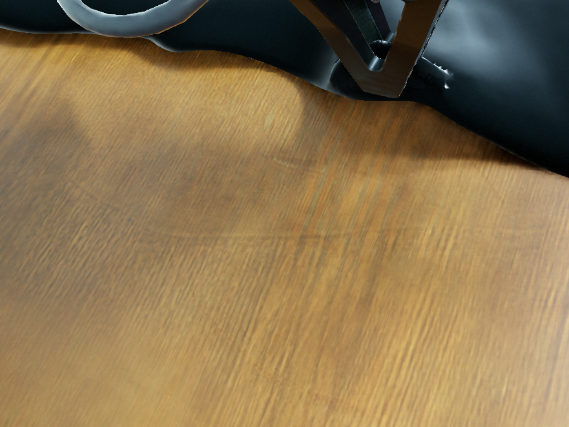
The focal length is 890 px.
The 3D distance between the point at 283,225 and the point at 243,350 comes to 5.2 centimeters.
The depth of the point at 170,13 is 21.6 centimeters.
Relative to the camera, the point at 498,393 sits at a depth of 27.7 centimeters.
